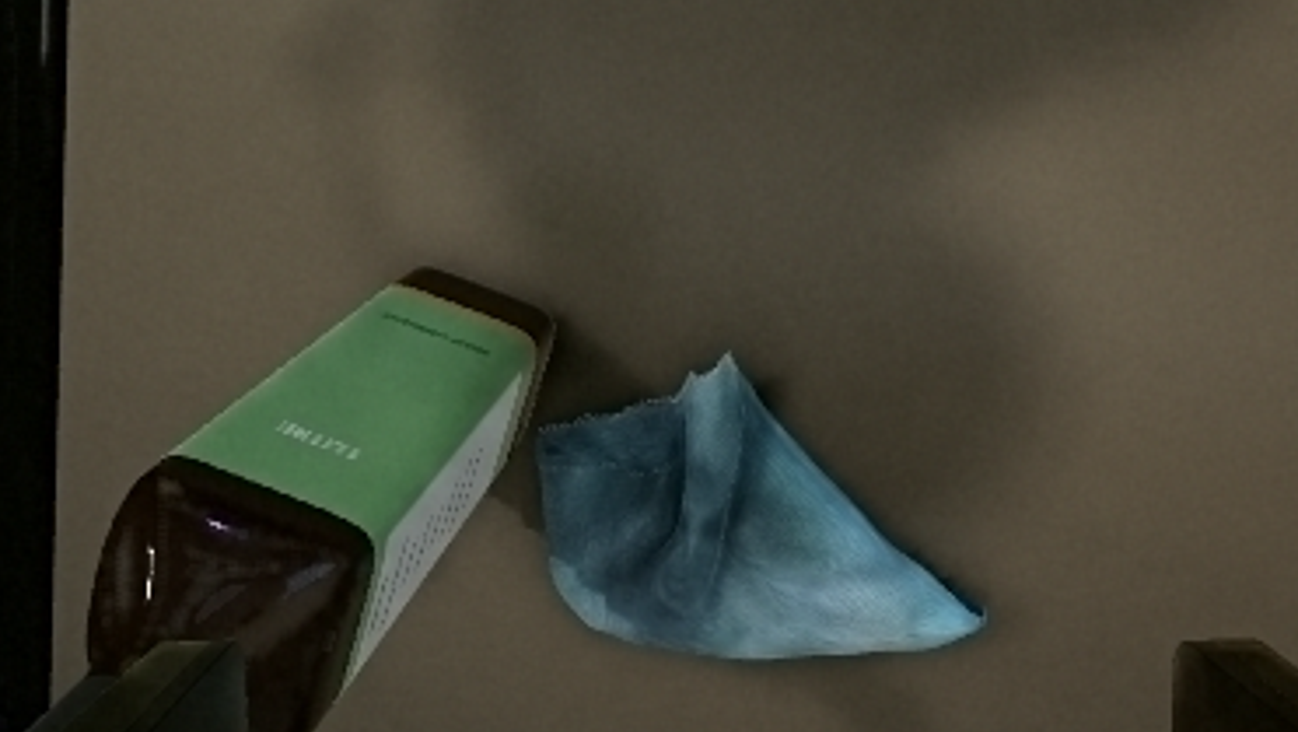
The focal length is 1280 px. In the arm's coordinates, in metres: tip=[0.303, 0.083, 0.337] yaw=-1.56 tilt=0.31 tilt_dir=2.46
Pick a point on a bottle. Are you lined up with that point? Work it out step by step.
Bottle: pixel (355, 453)
Where the gripper would land: (855, 95)
Error right in the picture ≈ -0.144 m
Error up in the picture ≈ -0.091 m
Picture right, in the arm's axes = (cos(yaw), sin(yaw)) = (cos(-1.56), sin(-1.56)) = (0.011, -1.000)
Picture up, in the arm's axes = (-sin(yaw), cos(yaw)) = (1.000, 0.011)
Move = error right × picture right + error up × picture up = -0.144 × (0.011, -1.000) + (-0.091) × (1.000, 0.011) = (-0.093, 0.143) m
Target = tip + move = (0.303, 0.083) + (-0.093, 0.143) = (0.210, 0.226) m
Distance to move = √((-0.093)² + 0.143²) = 0.171 m
Lined up (within 0.02 m)? 0.171 ≥ 0.02, so no
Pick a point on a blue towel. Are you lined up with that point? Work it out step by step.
Blue towel: pixel (701, 506)
Where the gripper would land: (855, 95)
Error right in the picture ≈ -0.055 m
Error up in the picture ≈ -0.174 m
Picture right, in the arm's axes = (cos(yaw), sin(yaw)) = (cos(-1.56), sin(-1.56)) = (0.011, -1.000)
Picture up, in the arm's axes = (-sin(yaw), cos(yaw)) = (1.000, 0.011)
Move = error right × picture right + error up × picture up = -0.055 × (0.011, -1.000) + (-0.174) × (1.000, 0.011) = (-0.175, 0.053) m
Target = tip + move = (0.303, 0.083) + (-0.175, 0.053) = (0.128, 0.136) m
Distance to move = √((-0.175)² + 0.053²) = 0.183 m
Lined up (within 0.02 m)? 0.183 ≥ 0.02, so no
